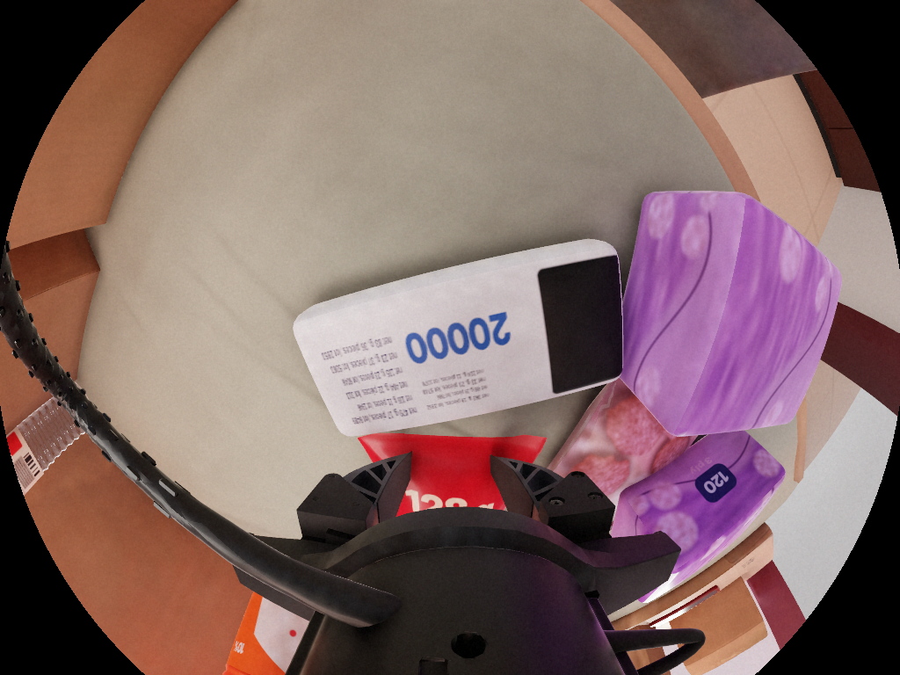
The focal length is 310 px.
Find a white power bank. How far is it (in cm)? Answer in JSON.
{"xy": [526, 309], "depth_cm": 11.9}
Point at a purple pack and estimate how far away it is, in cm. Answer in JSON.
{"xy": [692, 332], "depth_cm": 8.8}
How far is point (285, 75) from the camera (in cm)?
10.2
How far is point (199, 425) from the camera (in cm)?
18.4
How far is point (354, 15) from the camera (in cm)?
9.0
